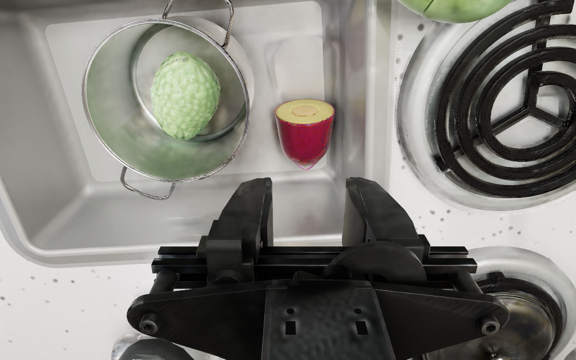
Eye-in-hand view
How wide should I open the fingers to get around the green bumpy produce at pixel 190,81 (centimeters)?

The real width of the green bumpy produce at pixel 190,81 is roughly 4.2 cm.

